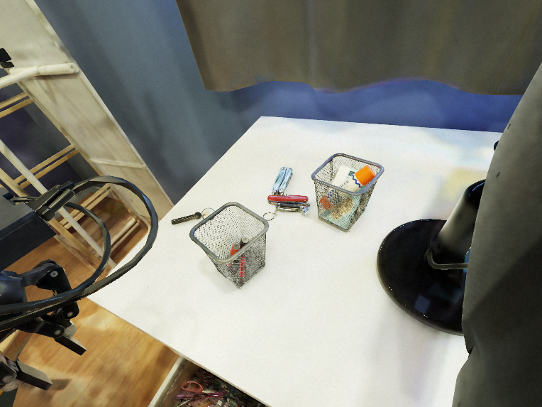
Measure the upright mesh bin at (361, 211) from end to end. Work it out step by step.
Actual span ≈ 13.3 cm
Edges: (324, 222), (355, 157)
Apparent span = sqrt((355 - 324)^2 + (222 - 157)^2) = 72 px
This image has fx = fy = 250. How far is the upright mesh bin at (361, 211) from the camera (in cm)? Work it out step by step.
Distance = focal length * actual span / apparent span = 250 * 13.3 / 72 = 46.2 cm
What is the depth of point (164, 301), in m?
0.447
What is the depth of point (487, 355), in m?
0.161
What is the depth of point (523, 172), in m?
0.172
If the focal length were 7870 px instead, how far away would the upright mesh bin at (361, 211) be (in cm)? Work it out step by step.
Distance = focal length * actual span / apparent span = 7870 * 13.3 / 72 = 1453.8 cm
